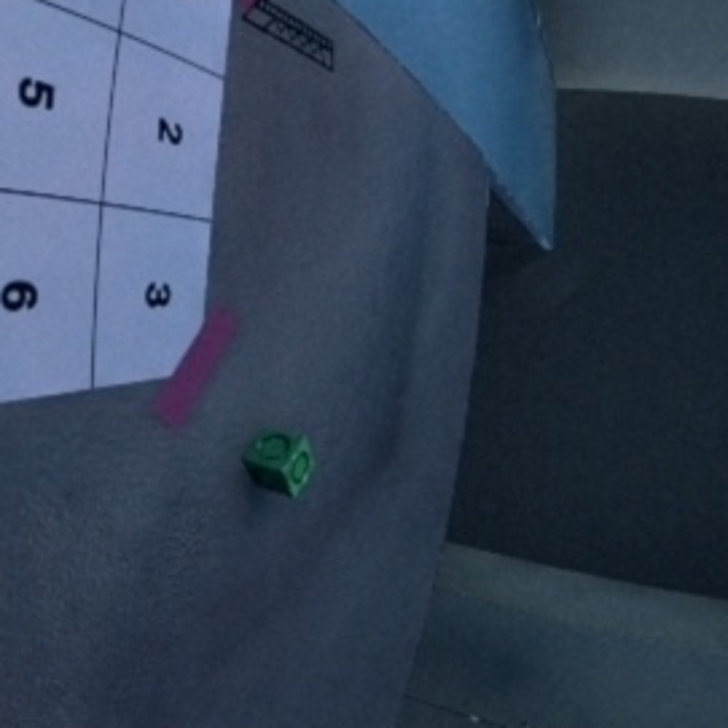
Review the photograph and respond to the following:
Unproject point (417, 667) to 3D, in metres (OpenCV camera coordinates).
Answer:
(0.230, 1.048, 1.821)

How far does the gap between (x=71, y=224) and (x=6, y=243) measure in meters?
0.024

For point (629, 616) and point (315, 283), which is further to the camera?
point (629, 616)

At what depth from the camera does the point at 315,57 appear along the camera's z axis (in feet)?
0.884

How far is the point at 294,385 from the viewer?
0.295m

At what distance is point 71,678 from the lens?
6.87 inches

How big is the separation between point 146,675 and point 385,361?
26.7cm

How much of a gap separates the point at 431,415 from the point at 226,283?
1.184 feet

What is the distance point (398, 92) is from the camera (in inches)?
14.97

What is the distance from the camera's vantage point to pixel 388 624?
1.883ft

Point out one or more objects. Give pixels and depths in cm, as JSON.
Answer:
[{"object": "green cube", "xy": [291, 468], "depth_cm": 25.5}]

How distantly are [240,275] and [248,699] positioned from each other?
0.259 m

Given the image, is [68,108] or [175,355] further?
[175,355]

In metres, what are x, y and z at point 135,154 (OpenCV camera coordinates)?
(-0.074, -0.070, 0.170)

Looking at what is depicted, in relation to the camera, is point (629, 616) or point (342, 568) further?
point (629, 616)

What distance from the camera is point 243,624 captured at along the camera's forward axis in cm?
28.8

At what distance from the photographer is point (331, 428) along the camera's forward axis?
347 millimetres

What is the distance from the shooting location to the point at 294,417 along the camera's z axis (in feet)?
0.987
